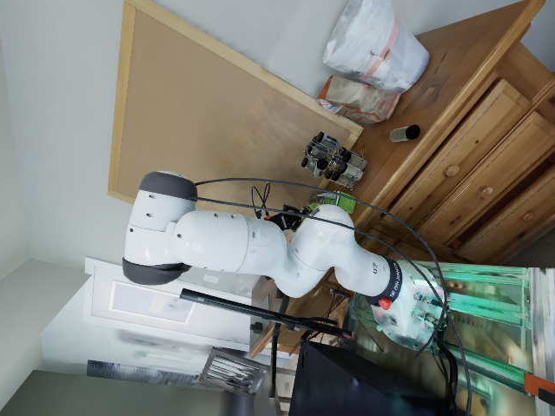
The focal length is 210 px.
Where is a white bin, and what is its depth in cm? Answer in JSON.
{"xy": [372, 26], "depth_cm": 67.1}
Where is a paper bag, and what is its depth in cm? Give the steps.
Location: (349, 103)
Edges: (322, 90), (392, 111)
Apparent size = √((392 - 322)² + (111 - 90)²) = 73 px
Actual size ≈ 31.0 cm
Distance = focal length × actual size / apparent size = 210 × 31.0 / 73 = 89.2 cm
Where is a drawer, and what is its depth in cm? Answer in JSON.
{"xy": [483, 192], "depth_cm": 80.6}
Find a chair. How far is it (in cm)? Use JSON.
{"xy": [267, 413], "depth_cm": 168.4}
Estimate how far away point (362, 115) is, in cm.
89.6
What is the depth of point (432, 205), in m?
0.84
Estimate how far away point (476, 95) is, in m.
0.66
